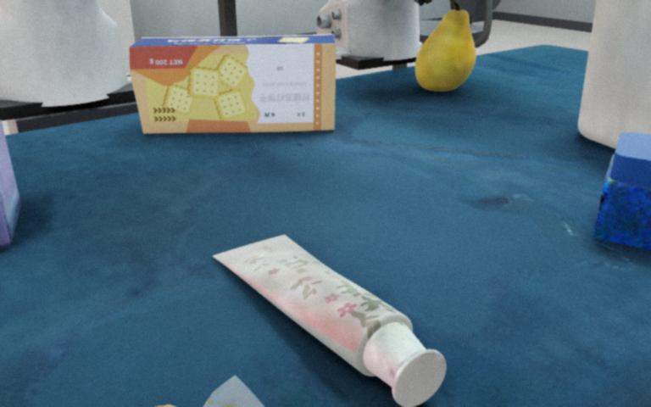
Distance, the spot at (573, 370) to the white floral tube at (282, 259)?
6.7 inches

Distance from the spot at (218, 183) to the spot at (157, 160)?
3.4 inches

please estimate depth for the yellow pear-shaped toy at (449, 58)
29.5 inches

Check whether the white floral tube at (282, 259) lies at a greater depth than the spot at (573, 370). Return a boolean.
True

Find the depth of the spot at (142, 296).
13.6 inches

